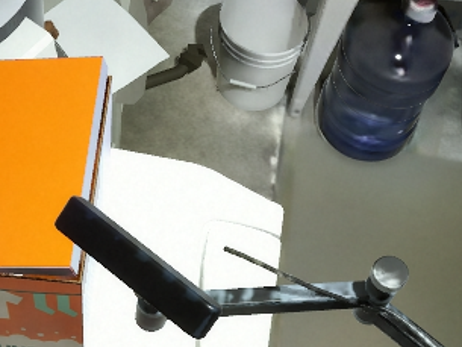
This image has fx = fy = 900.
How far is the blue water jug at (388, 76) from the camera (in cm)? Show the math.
Real size ≈ 26.5 cm
Edge pixels: (336, 57), (434, 93)
Size in the image = √((434 - 336)² + (93 - 57)²) = 104 px
Depth = focal length · real size / size in the image = 900 · 26.5 / 104 = 229.3 cm
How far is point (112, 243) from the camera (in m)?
0.775
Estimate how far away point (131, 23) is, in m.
2.092
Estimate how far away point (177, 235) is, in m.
1.301
